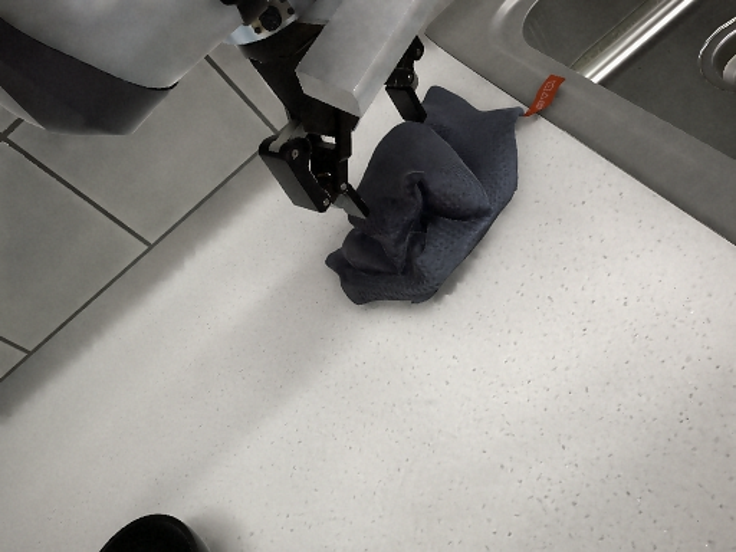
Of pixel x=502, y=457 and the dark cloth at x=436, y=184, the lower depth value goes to pixel x=502, y=457.
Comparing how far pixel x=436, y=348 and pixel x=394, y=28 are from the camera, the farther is pixel x=436, y=348.
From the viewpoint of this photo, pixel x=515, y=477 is 0.423 meters away.
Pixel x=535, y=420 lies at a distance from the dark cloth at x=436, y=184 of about 0.185 meters.
